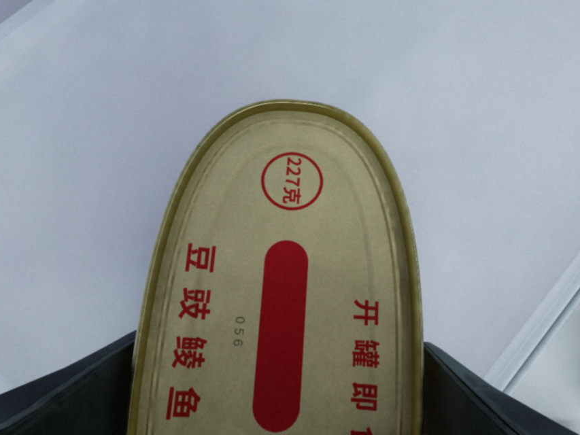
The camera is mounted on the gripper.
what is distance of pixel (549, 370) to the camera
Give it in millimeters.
about 482 mm

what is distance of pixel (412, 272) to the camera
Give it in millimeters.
about 116 mm

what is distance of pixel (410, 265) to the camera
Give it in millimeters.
about 117 mm

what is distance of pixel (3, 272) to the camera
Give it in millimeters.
about 196 mm

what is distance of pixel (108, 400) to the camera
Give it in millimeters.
about 108 mm

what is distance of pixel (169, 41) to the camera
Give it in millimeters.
about 230 mm

